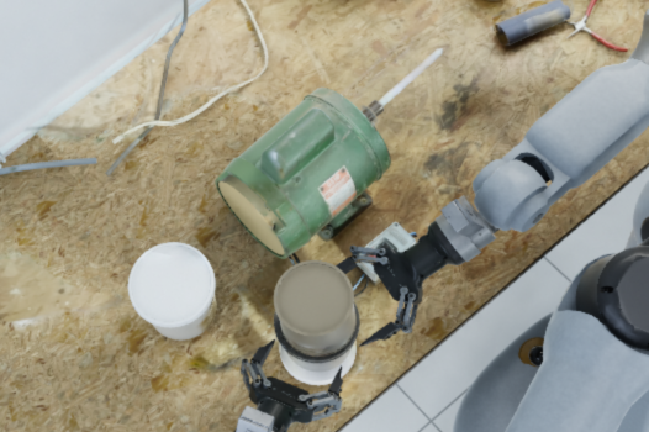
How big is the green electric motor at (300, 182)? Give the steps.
Real span: about 25.9 cm
Opposite edges: (247, 230), (372, 120)
Apparent span = sqrt((372 - 247)^2 + (230 - 120)^2) = 167 px
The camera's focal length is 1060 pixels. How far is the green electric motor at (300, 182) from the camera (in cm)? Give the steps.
Depth = focal length * real span / apparent span = 1060 * 25.9 / 167 = 164.4 cm
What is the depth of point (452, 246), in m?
1.445
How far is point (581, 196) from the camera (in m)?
1.624
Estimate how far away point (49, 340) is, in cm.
166.1
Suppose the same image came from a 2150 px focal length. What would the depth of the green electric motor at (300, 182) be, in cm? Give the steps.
Depth = focal length * real span / apparent span = 2150 * 25.9 / 167 = 333.4 cm
